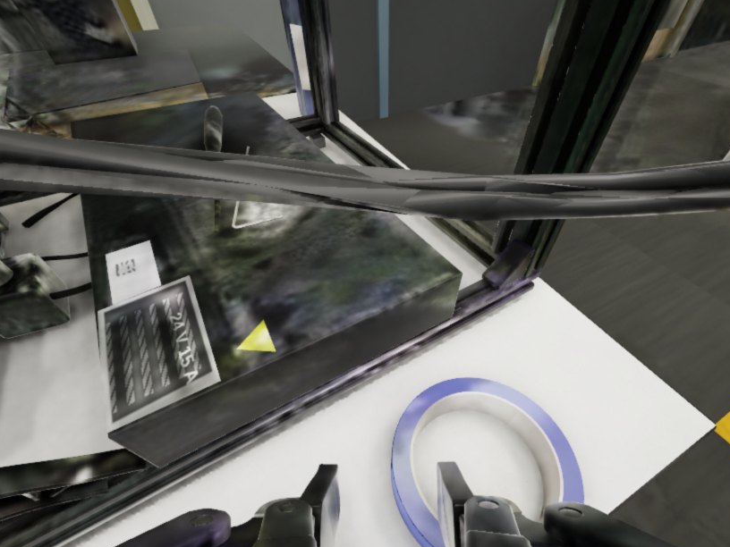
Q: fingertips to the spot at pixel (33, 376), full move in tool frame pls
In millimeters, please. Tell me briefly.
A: Shift 254 mm left, 36 mm up and 109 mm forward.
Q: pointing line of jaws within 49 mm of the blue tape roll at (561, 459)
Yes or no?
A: No.
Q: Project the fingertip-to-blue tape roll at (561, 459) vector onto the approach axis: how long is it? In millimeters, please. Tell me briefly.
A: Around 53 mm forward.
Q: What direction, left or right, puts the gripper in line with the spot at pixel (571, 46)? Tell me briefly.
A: From what I can see, right.
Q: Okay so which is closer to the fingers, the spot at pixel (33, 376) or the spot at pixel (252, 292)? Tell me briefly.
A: It's the spot at pixel (252, 292).
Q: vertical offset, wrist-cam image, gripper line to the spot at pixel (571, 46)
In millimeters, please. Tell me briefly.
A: Just 212 mm up.
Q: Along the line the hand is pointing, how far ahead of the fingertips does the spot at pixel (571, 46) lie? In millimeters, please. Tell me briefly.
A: That'd be 18 mm.
